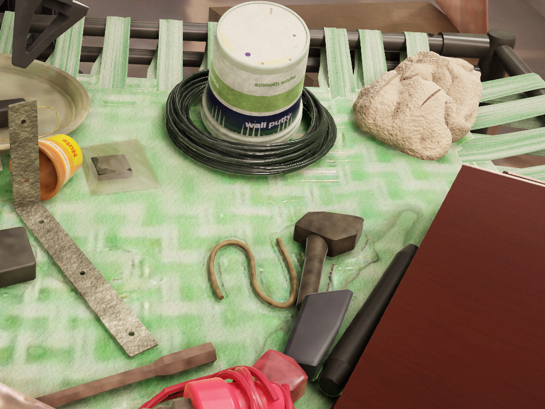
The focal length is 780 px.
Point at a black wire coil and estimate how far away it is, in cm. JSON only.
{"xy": [261, 165], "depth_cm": 80.3}
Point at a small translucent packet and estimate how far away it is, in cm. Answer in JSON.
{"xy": [132, 170], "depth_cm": 79.9}
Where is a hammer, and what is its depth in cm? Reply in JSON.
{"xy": [334, 238], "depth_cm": 70.0}
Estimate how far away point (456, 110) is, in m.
0.87
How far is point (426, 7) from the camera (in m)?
1.91
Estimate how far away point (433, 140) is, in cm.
84.1
